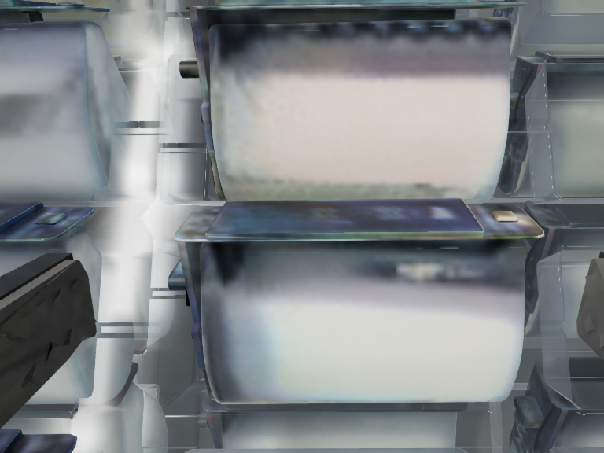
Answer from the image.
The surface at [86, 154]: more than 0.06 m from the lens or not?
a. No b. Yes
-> b. Yes
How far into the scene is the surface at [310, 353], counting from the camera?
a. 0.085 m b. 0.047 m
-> a. 0.085 m
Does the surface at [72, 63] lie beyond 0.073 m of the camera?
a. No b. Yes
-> b. Yes
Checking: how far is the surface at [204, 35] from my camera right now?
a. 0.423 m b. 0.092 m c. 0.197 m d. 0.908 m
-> b. 0.092 m
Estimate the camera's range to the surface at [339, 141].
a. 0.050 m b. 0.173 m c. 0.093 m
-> c. 0.093 m
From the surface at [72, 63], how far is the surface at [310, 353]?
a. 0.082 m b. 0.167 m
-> a. 0.082 m
